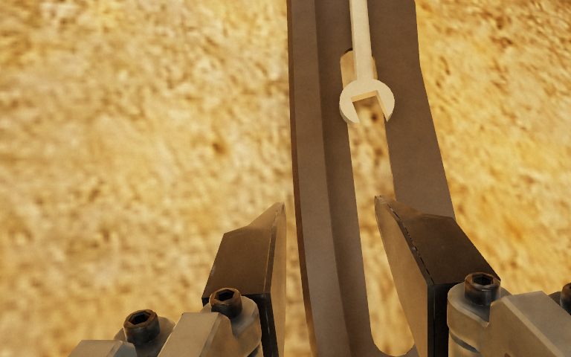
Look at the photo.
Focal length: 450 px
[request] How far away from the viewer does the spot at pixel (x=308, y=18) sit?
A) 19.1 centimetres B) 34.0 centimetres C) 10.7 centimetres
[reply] A) 19.1 centimetres
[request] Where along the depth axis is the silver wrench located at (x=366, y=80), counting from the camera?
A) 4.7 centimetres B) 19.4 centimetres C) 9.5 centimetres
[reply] B) 19.4 centimetres
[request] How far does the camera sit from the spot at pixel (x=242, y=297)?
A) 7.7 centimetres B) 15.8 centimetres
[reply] A) 7.7 centimetres
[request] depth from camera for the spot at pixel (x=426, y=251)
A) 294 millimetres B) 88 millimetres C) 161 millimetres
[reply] B) 88 millimetres
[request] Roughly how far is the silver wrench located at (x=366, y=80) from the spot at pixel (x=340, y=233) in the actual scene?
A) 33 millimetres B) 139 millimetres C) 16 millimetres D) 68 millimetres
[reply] D) 68 millimetres
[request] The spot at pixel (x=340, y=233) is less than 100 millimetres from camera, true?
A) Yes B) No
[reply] B) No
